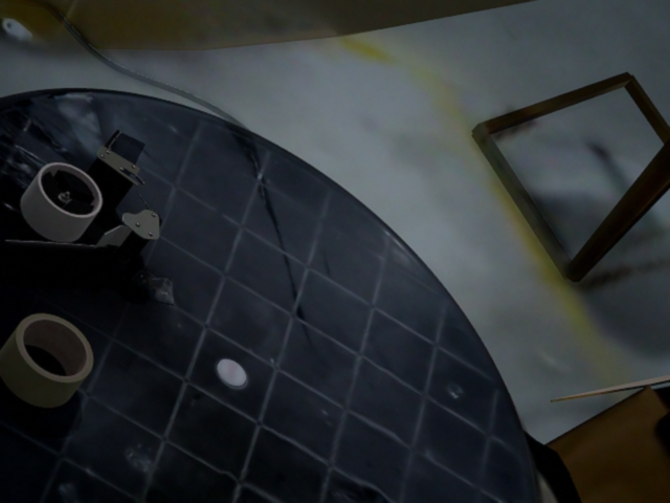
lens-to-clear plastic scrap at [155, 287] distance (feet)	7.8
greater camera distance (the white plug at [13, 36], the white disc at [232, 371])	white plug
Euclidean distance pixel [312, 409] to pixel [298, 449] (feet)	0.2
